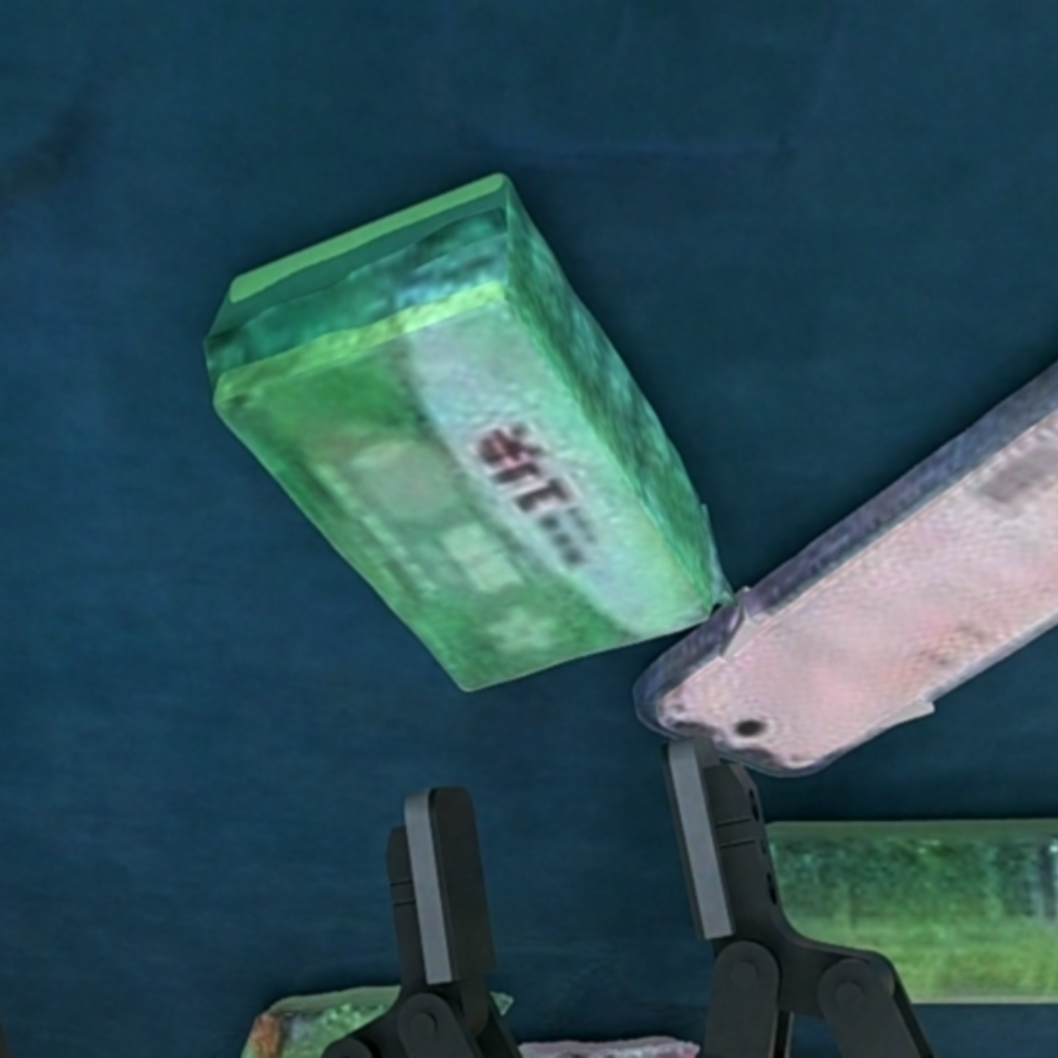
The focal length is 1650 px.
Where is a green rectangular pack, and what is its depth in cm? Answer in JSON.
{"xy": [347, 397], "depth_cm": 32.6}
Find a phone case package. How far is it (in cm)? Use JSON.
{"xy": [807, 642], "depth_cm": 42.9}
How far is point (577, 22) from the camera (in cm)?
30.8
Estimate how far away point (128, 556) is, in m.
0.425
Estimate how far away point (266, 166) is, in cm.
33.2
